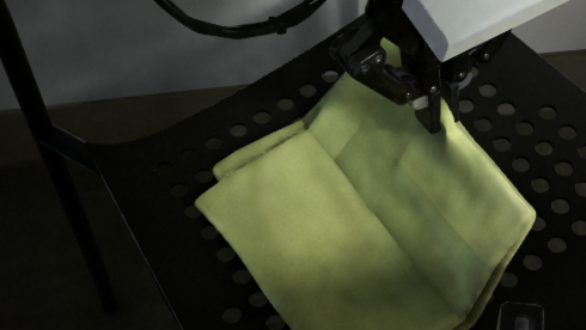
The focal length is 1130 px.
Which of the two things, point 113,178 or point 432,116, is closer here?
point 432,116

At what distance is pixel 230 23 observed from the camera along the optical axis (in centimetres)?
120.7

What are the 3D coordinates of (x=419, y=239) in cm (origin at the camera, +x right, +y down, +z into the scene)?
(8.6, 5.1, 77.1)

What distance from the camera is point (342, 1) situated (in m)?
1.195

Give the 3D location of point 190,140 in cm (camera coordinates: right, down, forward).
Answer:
(-7.9, -1.9, 86.9)

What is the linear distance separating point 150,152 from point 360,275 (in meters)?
0.197

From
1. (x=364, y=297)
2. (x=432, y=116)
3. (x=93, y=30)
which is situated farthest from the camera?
(x=93, y=30)

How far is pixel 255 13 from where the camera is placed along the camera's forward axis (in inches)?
47.14

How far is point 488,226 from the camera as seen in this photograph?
72.1 cm

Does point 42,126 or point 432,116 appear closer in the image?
point 432,116

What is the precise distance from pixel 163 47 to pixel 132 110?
0.119 metres

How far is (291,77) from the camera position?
0.900 metres

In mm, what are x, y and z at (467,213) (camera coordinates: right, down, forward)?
(113, 31, 733)

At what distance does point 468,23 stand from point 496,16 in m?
0.015

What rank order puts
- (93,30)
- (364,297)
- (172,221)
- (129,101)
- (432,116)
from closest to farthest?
(432,116)
(364,297)
(172,221)
(93,30)
(129,101)

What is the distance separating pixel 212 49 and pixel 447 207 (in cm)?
55.6

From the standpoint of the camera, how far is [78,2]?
1.155m

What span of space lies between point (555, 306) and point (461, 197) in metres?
0.118

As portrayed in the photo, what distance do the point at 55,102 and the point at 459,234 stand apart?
2.249 feet

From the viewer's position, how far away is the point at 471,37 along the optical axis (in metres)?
0.538

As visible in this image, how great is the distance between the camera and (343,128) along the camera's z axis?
828 millimetres

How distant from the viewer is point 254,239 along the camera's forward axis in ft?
2.611

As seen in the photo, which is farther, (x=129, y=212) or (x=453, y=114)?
(x=129, y=212)
